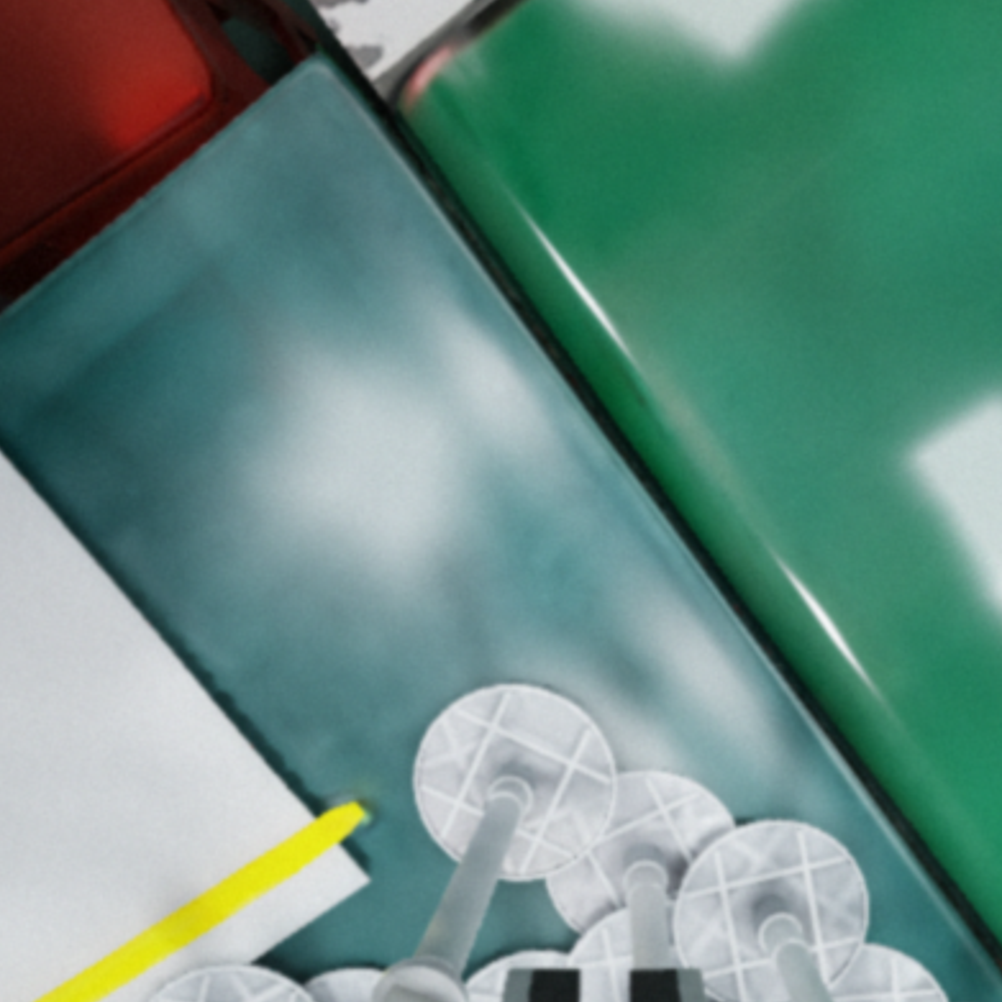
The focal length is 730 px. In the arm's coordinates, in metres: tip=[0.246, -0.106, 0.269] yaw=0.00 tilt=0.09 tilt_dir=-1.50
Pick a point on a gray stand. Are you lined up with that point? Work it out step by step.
Gray stand: pixel (506, 800)
Where the gripper would land: (606, 663)
Error right in the picture ≈ -0.043 m
Error up in the picture ≈ -0.049 m
Picture right, in the arm's axes = (cos(yaw), sin(yaw)) = (cos(0.00), sin(0.00)) = (1.000, 0.000)
Picture up, in the arm's axes = (-sin(yaw), cos(yaw)) = (0.000, 1.000)
Move = error right · picture right + error up · picture up = -0.043 · (1.000, 0.000) + (-0.049) · (0.000, 1.000) = (-0.043, -0.049) m
New position = tip + move = (0.246, -0.106) + (-0.043, -0.049) = (0.203, -0.155) m
Length of the move = √((-0.043)² + (-0.049)²) = 0.065 m
Lined up (within 0.02 m)? 0.065 ≥ 0.02, so no
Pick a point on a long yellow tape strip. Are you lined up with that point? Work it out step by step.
Long yellow tape strip: pixel (280, 859)
Where the gripper would land: (606, 663)
Error right in the picture ≈ -0.154 m
Error up in the picture ≈ -0.094 m
Picture right, in the arm's axes = (cos(yaw), sin(yaw)) = (cos(0.00), sin(0.00)) = (1.000, 0.000)
Picture up, in the arm's axes = (-sin(yaw), cos(yaw)) = (0.000, 1.000)
Move = error right · picture right + error up · picture up = -0.154 · (1.000, 0.000) + (-0.094) · (0.000, 1.000) = (-0.154, -0.094) m
New position = tip + move = (0.246, -0.106) + (-0.154, -0.094) = (0.092, -0.200) m
Length of the move = √((-0.154)² + (-0.094)²) = 0.180 m
Lined up (within 0.02 m)? 0.180 ≥ 0.02, so no
